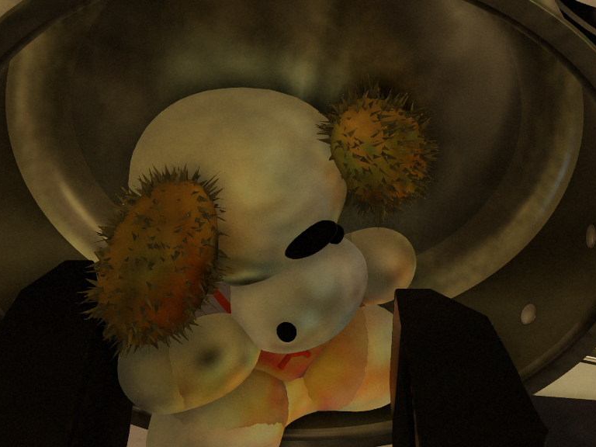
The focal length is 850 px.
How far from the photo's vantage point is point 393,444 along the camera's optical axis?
0.124 m

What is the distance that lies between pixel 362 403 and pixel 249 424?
0.022 meters

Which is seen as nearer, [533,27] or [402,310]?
[533,27]

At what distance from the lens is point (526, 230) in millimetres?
147

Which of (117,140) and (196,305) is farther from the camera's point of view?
(117,140)

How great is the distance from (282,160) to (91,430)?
1.65 inches

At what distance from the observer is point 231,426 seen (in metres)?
0.128

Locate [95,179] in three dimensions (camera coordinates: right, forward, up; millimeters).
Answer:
(-34, 145, 7)

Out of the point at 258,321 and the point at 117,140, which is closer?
the point at 258,321

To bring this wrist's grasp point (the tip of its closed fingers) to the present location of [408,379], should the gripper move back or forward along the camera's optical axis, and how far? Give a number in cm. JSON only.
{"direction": "back", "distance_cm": 2.1}

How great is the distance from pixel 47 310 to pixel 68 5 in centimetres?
4.2

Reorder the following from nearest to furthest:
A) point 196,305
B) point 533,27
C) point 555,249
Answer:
point 533,27 < point 196,305 < point 555,249

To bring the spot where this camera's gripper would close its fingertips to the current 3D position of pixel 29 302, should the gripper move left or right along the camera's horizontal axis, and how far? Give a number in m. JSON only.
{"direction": "left", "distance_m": 0.030}

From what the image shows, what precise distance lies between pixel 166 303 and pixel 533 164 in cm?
6.7

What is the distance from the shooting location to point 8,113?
129 mm

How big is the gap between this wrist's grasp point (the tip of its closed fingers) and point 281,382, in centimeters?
1.3

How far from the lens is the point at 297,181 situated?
113 mm

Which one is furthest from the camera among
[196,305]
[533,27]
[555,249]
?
[555,249]

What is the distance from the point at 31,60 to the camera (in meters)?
0.127

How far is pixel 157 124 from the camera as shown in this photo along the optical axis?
118mm

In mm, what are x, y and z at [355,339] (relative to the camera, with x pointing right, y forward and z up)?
(9, 138, -19)

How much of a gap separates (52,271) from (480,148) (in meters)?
0.070

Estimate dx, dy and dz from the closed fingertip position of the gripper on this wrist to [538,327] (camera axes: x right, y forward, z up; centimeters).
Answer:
(4.4, 1.0, -0.1)

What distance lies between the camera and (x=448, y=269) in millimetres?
158

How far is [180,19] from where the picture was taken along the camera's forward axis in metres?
0.122

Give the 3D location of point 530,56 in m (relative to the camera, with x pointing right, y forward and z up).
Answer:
(0.035, 0.125, 0.025)

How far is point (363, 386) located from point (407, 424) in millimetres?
38
